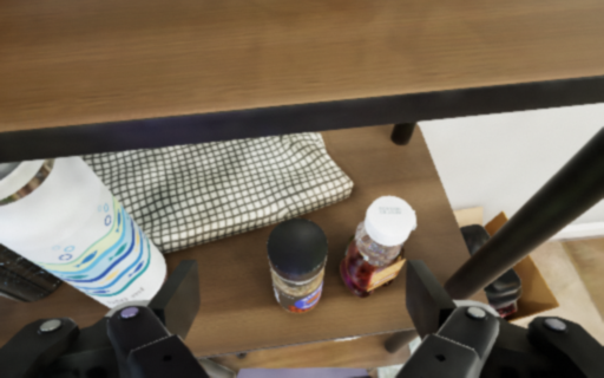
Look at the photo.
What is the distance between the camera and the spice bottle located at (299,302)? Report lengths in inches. 14.5
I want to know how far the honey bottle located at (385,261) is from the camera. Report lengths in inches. 13.9
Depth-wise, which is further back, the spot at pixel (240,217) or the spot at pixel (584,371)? spot at pixel (240,217)
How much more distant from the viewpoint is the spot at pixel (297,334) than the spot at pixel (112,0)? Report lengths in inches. 10.8
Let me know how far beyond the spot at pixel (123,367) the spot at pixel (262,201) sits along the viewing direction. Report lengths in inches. 15.0
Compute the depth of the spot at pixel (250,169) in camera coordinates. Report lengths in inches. 19.6
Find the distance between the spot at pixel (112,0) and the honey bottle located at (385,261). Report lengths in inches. 11.9
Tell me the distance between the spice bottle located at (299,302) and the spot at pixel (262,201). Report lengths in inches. 5.9
